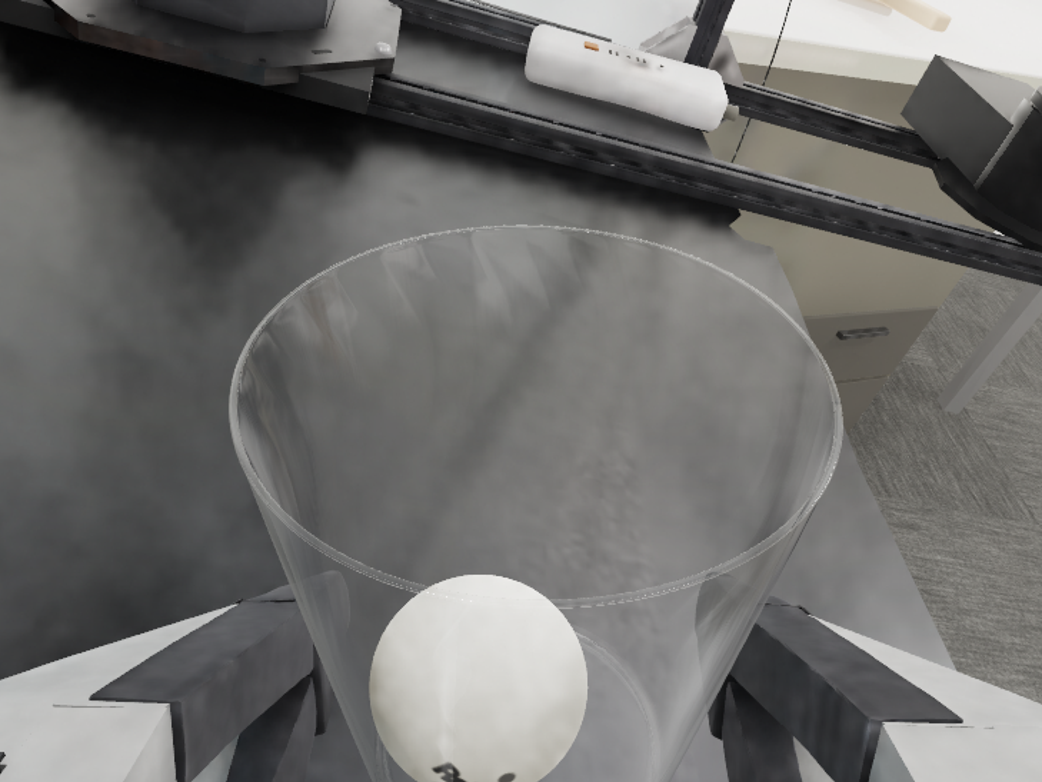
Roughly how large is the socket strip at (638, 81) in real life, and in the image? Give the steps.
True size ≈ 15.8 cm
Edge pixels: (527, 51), (738, 108)
Size in the image = √((738 − 527)² + (108 − 51)²) = 219 px
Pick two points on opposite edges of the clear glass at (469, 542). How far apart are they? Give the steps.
True size ≈ 8.7 cm
Edge pixels: (359, 751), (630, 237)
Size in the image = √((630 − 359)² + (751 − 237)²) = 581 px
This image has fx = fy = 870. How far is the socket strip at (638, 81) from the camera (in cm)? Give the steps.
Distance = focal length × true size ÷ size in the image = 870 × 15.8 ÷ 219 = 62.8 cm
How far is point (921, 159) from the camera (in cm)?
70.8
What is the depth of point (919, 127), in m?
0.70
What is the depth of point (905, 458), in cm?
177.7
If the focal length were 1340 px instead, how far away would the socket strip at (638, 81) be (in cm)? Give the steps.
Distance = focal length × true size ÷ size in the image = 1340 × 15.8 ÷ 219 = 96.7 cm
